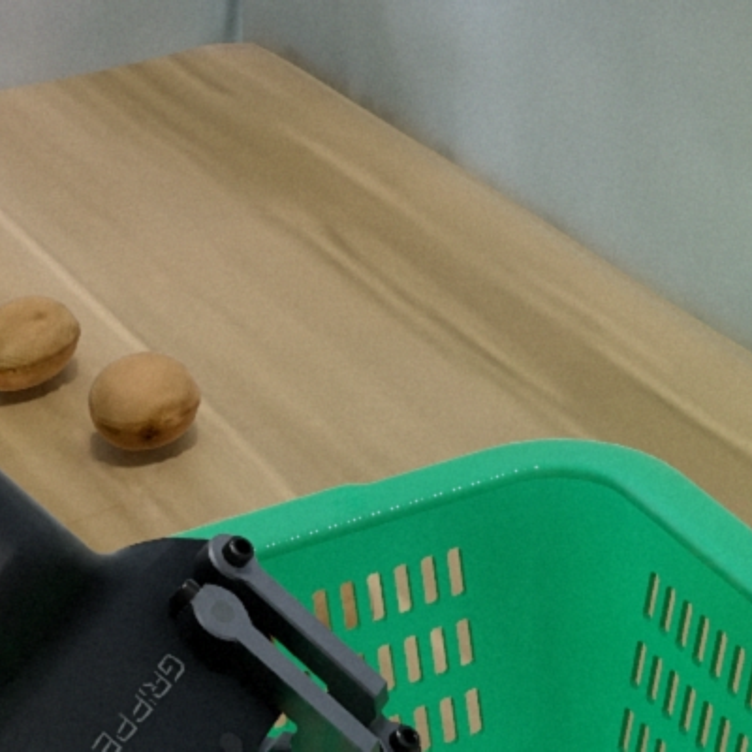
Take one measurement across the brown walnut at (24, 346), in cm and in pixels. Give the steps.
Real span ≈ 2.9 cm
Endpoints: (3, 302), (42, 381)
Apparent span = √((42 - 3)² + (381 - 302)²) = 88 px
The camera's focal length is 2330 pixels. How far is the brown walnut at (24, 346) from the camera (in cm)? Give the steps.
Depth = focal length × real span / apparent span = 2330 × 2.9 / 88 = 76.8 cm
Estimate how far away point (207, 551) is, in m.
0.410
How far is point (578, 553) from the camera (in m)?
0.542
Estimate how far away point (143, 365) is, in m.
0.741
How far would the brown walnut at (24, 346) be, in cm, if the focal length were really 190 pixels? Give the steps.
Depth = focal length × real span / apparent span = 190 × 2.9 / 88 = 6.3 cm
